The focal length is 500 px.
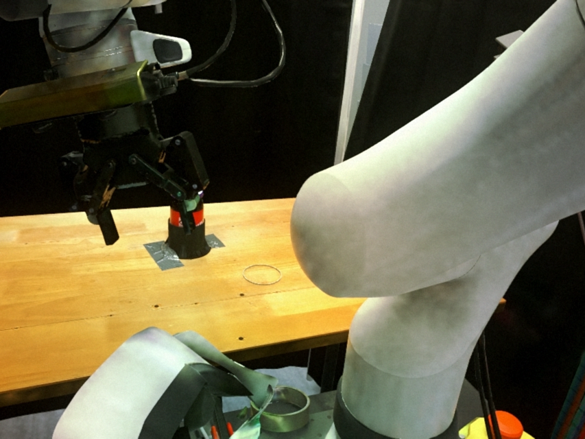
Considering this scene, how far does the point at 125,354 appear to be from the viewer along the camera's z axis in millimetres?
463

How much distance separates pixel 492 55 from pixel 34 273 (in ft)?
3.512

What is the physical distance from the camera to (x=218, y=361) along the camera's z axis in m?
0.549

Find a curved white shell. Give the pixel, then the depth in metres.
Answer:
(138, 371), 0.452 metres

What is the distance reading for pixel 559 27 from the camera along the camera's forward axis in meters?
0.258

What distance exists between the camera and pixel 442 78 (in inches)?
49.97

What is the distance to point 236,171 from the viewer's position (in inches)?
63.45

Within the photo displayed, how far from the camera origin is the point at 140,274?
988mm

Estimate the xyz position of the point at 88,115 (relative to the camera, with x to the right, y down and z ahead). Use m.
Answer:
(-0.192, -0.097, 0.468)

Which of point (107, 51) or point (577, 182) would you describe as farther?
point (107, 51)

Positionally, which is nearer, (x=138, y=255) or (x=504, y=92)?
(x=504, y=92)

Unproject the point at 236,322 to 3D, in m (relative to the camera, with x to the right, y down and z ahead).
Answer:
(-0.098, 0.179, 0.875)

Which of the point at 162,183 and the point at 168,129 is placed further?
the point at 168,129

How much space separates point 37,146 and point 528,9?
124.7cm

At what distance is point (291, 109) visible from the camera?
1602 millimetres

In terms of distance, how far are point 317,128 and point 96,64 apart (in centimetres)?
122.9

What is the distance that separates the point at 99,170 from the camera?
519 millimetres

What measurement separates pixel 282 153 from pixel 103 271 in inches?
32.46
